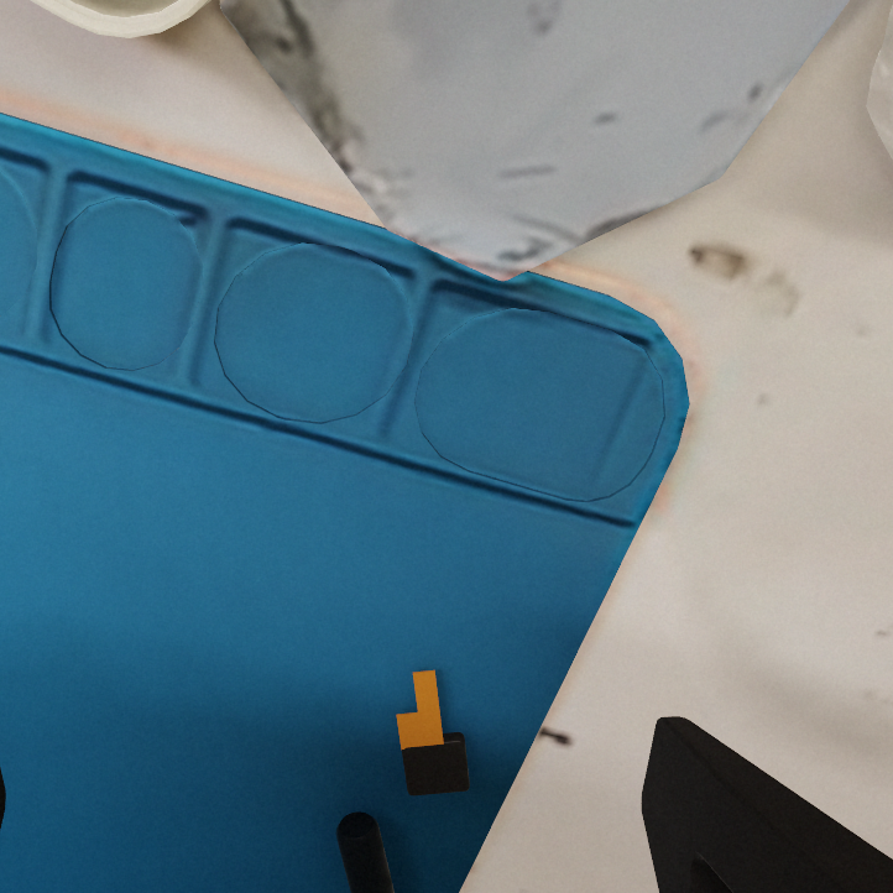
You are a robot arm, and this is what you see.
> Report the distance the spot at (403,146) lies ahead of the fingertips along the gripper's heading. Report lengths in cm. Format: JSON
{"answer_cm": 5.8}
> Is the target, the spot at (495,207), left or right of where the fingers are? Format: JSON
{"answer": "right"}
> Can you tell me the distance from the gripper's fingers to the spot at (484,152) (cm)? Format: JSON
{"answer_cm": 8.6}
> Shift the hand to face the spot at (403,146): how much over and up or down (cm)? Format: JSON Count left and down as positive.
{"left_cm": -1.1, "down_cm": -5.9}
